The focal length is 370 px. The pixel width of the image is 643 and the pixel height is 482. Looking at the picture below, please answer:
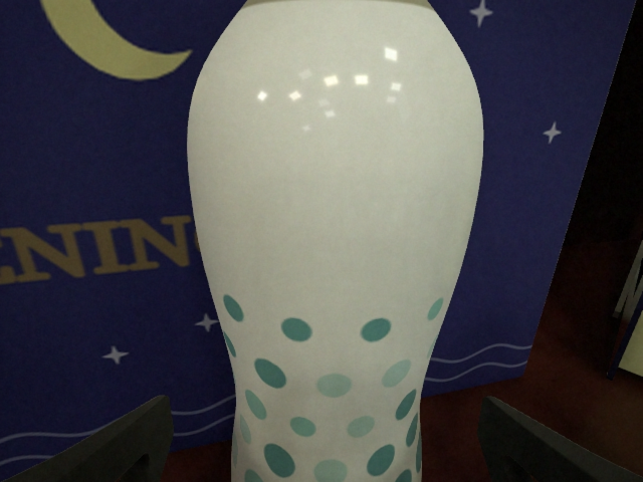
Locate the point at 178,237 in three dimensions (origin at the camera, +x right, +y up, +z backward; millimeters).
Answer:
(-51, 1, -130)

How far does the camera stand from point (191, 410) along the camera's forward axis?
16.2 cm

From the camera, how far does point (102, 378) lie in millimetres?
145

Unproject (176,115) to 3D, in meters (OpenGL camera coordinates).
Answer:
(-0.045, 0.039, -0.115)

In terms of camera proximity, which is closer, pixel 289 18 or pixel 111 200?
pixel 289 18

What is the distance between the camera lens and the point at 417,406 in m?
0.107

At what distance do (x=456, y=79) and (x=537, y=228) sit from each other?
0.437 feet

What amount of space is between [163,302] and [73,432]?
0.070 metres

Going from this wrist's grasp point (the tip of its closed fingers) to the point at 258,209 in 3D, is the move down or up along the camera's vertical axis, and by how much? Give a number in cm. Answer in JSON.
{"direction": "up", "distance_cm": 5.6}

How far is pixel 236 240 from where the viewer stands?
0.232 ft

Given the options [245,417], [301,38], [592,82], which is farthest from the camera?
[592,82]

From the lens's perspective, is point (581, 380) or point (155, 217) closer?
point (155, 217)

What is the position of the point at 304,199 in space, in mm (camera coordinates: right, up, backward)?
(-3, 7, -62)

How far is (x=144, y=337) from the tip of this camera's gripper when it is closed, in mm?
79

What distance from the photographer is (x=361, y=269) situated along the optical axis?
2.65 inches

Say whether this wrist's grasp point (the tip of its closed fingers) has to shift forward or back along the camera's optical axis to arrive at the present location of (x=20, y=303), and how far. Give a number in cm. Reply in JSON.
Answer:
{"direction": "forward", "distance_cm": 1.8}

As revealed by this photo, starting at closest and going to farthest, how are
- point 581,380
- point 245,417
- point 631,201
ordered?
point 245,417, point 581,380, point 631,201

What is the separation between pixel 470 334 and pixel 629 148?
31.3 cm

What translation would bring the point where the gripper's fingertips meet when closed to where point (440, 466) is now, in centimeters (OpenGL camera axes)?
(5.2, -5.1, -5.9)

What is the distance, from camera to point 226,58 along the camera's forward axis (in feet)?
0.218

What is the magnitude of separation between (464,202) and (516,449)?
0.061 metres

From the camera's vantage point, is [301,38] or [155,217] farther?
[155,217]

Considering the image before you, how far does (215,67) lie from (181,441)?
164 millimetres

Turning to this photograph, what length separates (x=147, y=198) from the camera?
0.123 m

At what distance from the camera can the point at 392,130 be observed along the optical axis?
60 mm

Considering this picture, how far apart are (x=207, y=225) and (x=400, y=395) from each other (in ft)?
0.204

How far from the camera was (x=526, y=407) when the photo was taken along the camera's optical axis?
0.196m
